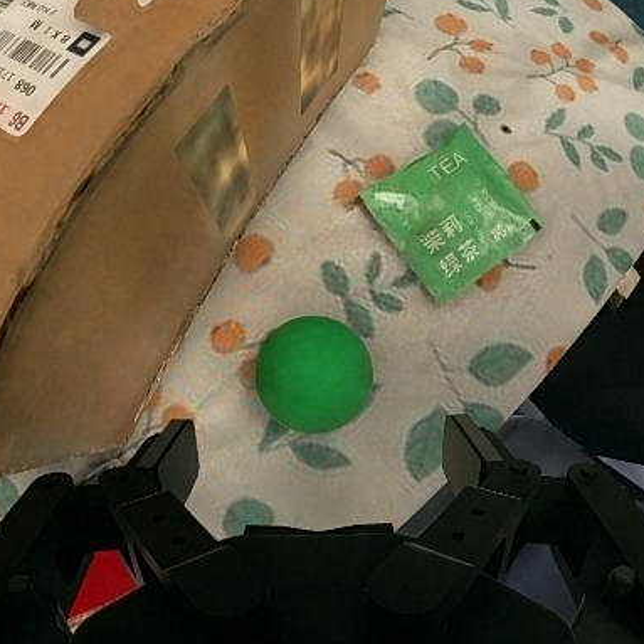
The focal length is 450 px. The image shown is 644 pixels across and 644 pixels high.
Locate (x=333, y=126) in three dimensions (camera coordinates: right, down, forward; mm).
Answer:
(8, -136, 292)

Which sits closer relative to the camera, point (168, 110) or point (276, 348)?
point (168, 110)

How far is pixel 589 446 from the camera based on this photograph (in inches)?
21.34

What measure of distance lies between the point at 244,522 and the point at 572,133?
367mm

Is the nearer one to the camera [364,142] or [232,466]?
[232,466]

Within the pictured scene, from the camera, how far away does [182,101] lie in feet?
0.45

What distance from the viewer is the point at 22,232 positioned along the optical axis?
0.349ft

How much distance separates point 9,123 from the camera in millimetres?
109

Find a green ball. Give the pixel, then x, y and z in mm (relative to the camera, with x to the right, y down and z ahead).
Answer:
[335, 382], at (6, 28, 208)

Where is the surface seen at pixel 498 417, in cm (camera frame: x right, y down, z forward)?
(11.1, 6.0, 26.1)

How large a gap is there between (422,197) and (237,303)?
135mm

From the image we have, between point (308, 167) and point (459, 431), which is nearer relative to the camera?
point (459, 431)

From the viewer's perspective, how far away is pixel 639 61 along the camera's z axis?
0.31 metres

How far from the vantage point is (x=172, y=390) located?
0.27 meters

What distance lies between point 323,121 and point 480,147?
0.11 m

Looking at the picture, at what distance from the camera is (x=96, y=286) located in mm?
154

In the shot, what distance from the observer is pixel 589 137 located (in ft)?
0.96

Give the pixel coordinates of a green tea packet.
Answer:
[434, 212]

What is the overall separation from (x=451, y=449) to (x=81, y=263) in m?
0.14
